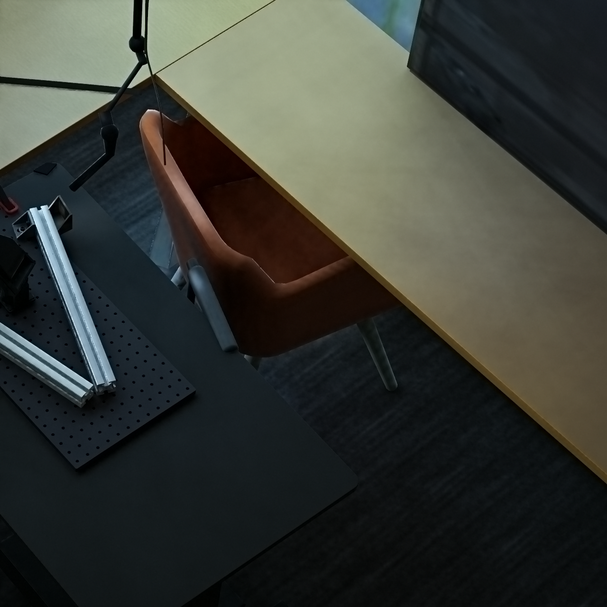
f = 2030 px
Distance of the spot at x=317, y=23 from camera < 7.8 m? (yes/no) Yes.
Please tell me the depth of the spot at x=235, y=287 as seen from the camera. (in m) Roughly 4.31 m.
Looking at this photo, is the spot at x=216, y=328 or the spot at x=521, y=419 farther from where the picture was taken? The spot at x=521, y=419.
